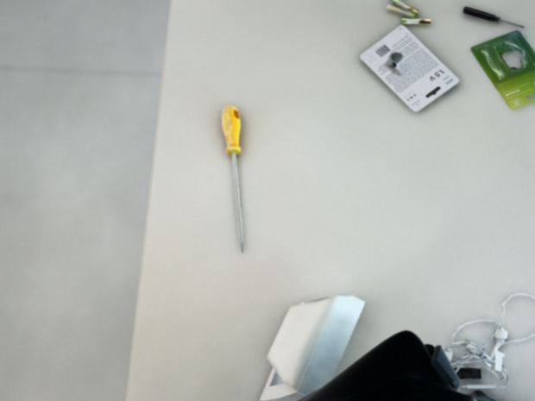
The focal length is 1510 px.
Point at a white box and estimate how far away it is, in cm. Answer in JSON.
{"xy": [316, 354], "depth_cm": 177.0}
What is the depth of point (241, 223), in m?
1.926
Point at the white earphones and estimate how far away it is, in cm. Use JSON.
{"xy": [500, 332], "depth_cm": 184.5}
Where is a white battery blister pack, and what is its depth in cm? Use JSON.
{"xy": [409, 60], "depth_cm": 206.9}
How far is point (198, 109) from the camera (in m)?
2.025
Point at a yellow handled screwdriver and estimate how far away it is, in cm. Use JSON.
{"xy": [229, 115], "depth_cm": 199.2}
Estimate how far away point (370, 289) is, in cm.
188.9
